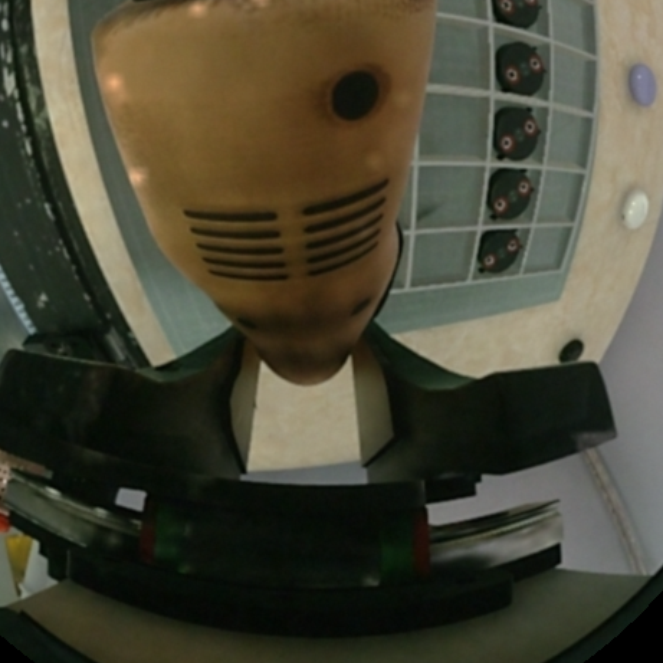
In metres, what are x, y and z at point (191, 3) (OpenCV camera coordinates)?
(-0.010, -0.024, 0.013)

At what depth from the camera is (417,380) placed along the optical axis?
7.3cm

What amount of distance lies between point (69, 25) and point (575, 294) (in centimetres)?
59.4

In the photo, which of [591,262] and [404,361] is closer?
[404,361]

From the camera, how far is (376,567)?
0.026 meters

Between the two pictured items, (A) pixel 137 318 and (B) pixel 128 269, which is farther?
(A) pixel 137 318

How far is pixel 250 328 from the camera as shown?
2.67 inches

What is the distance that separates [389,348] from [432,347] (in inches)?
10.75

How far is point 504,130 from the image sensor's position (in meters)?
0.186

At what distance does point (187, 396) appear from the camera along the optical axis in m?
0.065

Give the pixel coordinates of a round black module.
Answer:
(509, 122)

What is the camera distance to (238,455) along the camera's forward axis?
106 millimetres

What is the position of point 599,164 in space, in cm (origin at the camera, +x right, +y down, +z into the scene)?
(28.8, -15.8, 22.4)

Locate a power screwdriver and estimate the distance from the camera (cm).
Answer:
(246, 99), 2.0 cm

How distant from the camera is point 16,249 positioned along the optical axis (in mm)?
205

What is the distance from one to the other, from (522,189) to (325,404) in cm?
32.2

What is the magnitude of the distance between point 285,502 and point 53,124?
301mm

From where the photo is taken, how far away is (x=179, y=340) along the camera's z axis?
30.2 centimetres

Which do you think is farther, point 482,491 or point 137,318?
point 482,491
